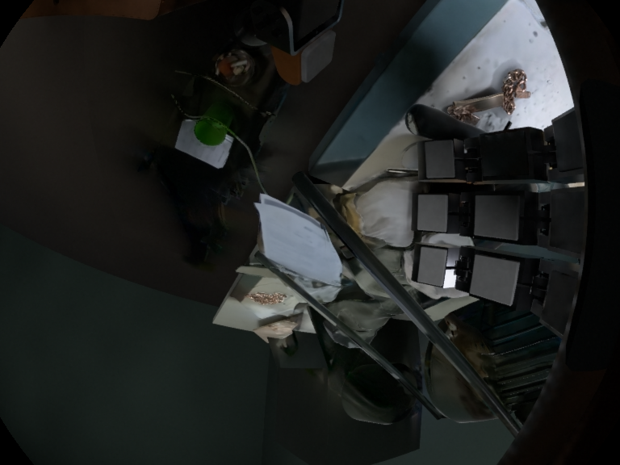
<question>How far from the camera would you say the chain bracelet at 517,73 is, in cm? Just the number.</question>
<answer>10.9</answer>
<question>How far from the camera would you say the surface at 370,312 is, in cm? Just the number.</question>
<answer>38.7</answer>
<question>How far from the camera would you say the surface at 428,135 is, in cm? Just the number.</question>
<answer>15.1</answer>
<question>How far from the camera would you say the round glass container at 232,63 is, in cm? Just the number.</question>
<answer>43.6</answer>
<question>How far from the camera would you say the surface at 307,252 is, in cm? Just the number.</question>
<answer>28.0</answer>
